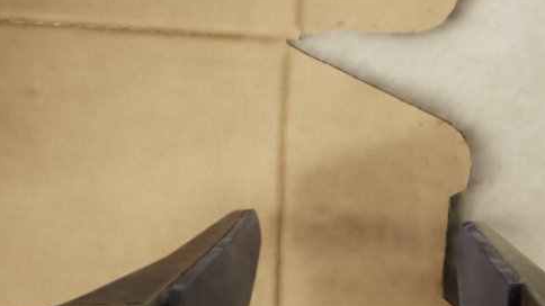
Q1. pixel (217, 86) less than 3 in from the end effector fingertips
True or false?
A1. True.

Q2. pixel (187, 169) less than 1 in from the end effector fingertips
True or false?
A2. False.

